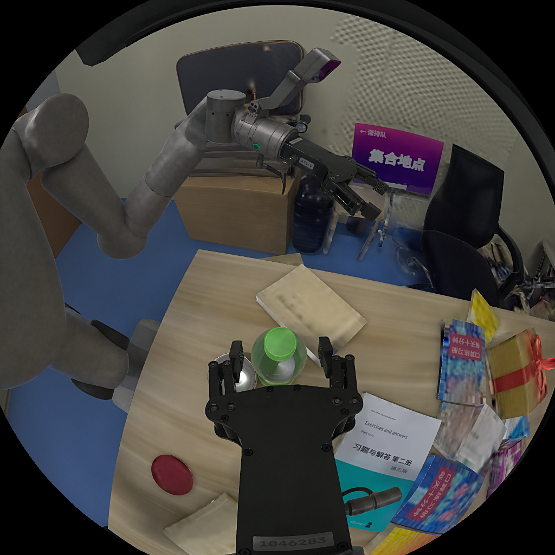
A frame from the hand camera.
How long would a straight line from the blue paperback book at (466, 377) to point (102, 206) be in millimetres?

809 millimetres.

Which one is closer up, the blue paperback book at (466, 377) or the office chair at (453, 241)?

The blue paperback book.

Looking at this photo, what's the depth of the white booklet at (478, 405) in millimetres?

256 millimetres.

How far off is the blue booklet at (429, 460) from whoever took this picture in millimetres?

218 millimetres.

I'm wondering how far the brownish-grey booklet at (452, 426) is from the office chair at (453, 241). Use millimetres.

1074 millimetres.

